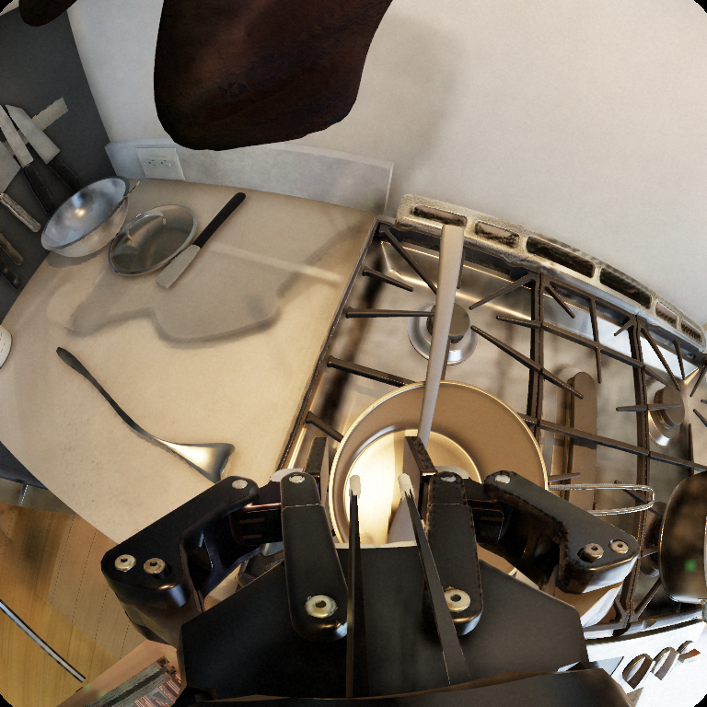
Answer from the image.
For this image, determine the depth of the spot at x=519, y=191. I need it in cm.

45.3

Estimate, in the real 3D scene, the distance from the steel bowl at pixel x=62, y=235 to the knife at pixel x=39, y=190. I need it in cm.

11.5

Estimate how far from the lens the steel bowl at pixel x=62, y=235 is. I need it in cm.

48.0

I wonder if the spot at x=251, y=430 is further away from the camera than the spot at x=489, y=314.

No.

